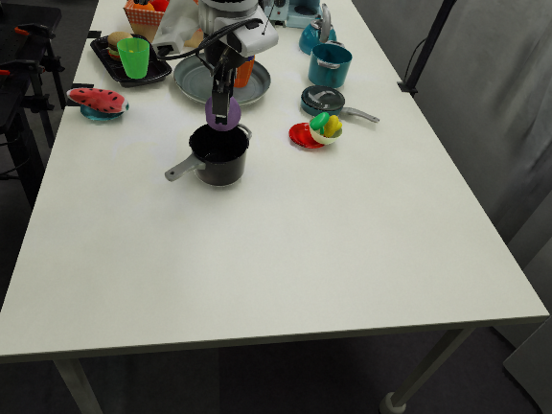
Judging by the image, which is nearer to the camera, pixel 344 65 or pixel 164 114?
pixel 164 114

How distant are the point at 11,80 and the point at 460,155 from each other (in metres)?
1.596

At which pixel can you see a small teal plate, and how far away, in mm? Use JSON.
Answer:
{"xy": [83, 110], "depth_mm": 992}

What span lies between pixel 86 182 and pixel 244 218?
0.321 m

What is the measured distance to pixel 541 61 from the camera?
1382mm

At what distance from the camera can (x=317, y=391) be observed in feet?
4.641

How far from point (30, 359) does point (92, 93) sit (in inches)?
22.95

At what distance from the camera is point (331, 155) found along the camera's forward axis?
3.324 ft

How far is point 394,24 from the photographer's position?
220.8 centimetres

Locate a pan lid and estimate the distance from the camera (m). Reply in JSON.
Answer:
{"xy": [332, 100], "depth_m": 1.108}

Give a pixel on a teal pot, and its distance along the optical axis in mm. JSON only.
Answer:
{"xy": [329, 64], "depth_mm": 1150}

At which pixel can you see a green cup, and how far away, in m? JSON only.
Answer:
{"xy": [133, 64], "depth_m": 1.084}

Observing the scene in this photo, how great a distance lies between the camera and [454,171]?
3.391 feet

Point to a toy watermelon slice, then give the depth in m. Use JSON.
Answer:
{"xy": [107, 103], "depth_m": 0.972}

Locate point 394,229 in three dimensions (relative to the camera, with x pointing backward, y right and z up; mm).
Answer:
(-875, 238, -45)

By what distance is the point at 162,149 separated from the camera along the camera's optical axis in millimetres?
952

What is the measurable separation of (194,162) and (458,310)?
21.54 inches

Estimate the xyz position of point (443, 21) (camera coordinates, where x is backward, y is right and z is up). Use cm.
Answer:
(-112.8, 43.3, 48.0)

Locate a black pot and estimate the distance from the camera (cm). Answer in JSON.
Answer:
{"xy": [222, 148], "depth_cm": 94.3}

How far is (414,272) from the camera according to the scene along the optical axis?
805 mm

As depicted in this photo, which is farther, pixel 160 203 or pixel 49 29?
pixel 49 29

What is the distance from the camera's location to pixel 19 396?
1287 millimetres

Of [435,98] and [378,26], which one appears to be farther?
[378,26]
